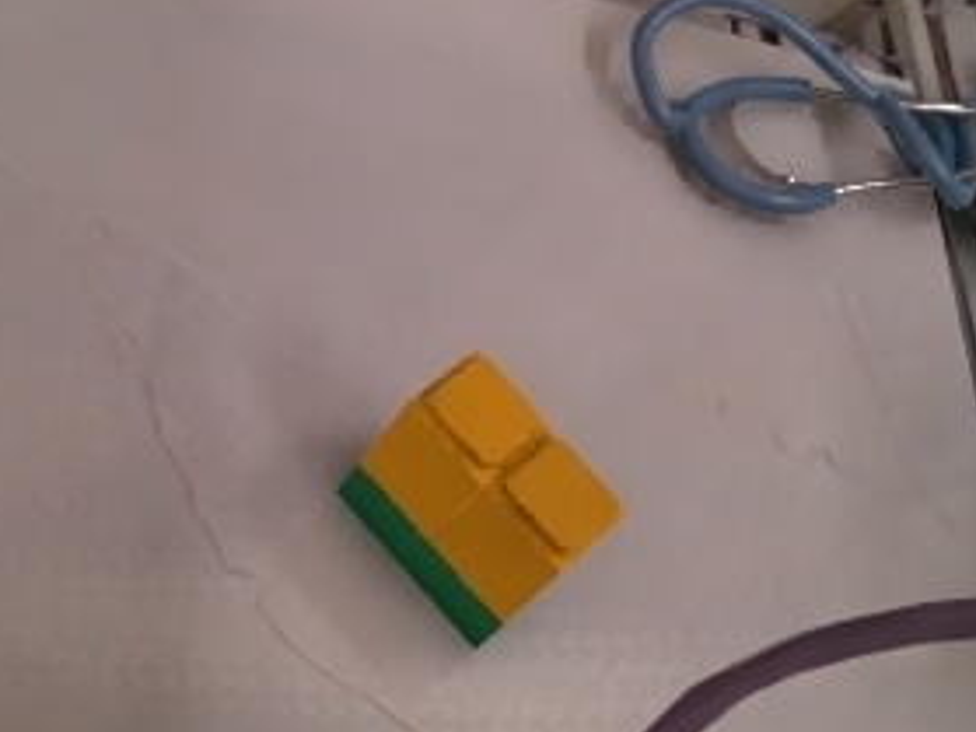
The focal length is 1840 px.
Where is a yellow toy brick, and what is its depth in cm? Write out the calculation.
Pixel: (467, 401)
Edge pixels: (391, 498), (512, 385)
Apparent size = sqrt((512 - 391)^2 + (498 - 385)^2) = 166 px
Actual size ≈ 5.1 cm
Depth = focal length * actual size / apparent size = 1840 * 5.1 / 166 = 56.5 cm
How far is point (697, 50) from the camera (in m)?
0.73
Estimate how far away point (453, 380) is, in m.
0.52
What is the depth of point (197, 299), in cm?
58.3
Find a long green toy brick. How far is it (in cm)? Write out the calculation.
Pixel: (379, 513)
Edge pixels: (346, 477), (489, 638)
Apparent size = sqrt((489 - 346)^2 + (638 - 477)^2) = 215 px
Actual size ≈ 6.4 cm
Depth = focal length * actual size / apparent size = 1840 * 6.4 / 215 = 54.8 cm
